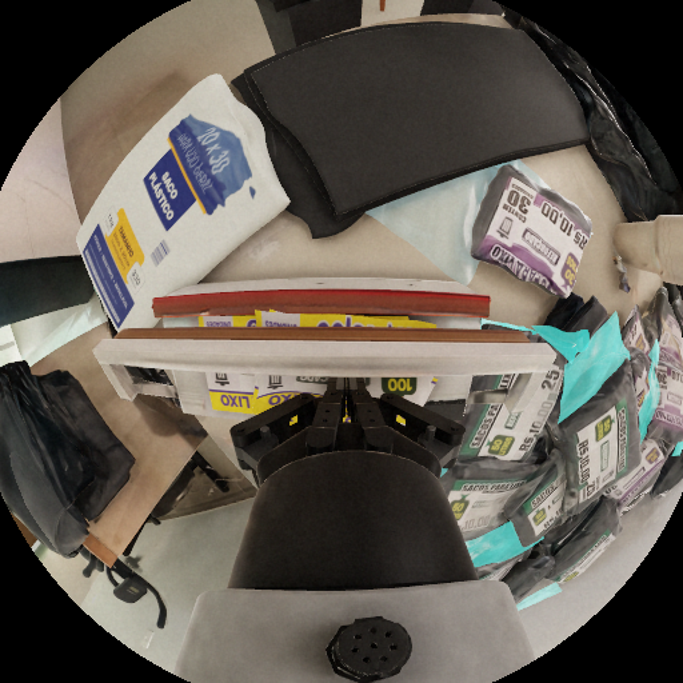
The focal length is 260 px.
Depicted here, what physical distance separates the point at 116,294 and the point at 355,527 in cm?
38.0

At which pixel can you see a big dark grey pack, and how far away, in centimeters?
(590, 387), 21.0 centimeters

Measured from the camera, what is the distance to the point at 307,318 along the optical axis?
0.20 m

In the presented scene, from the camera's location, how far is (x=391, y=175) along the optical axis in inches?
8.06

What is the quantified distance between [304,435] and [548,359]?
0.521 feet

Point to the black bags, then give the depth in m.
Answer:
(75, 442), 0.257 m

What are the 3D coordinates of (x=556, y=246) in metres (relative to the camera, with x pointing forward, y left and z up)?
(0.195, -0.232, 0.103)

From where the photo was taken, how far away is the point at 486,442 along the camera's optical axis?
26.8 centimetres

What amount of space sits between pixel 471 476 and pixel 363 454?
291 mm

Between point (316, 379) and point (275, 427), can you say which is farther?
point (316, 379)

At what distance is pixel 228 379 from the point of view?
0.706 feet

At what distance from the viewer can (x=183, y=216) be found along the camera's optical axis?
21.6 centimetres

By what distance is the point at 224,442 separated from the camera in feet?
1.04

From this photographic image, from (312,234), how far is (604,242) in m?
0.44

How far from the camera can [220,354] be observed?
132mm

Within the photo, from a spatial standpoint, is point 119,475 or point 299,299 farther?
point 119,475

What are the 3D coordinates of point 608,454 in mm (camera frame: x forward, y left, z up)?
(193, -375, -158)

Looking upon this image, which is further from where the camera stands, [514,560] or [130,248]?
[514,560]

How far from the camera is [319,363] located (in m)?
0.13
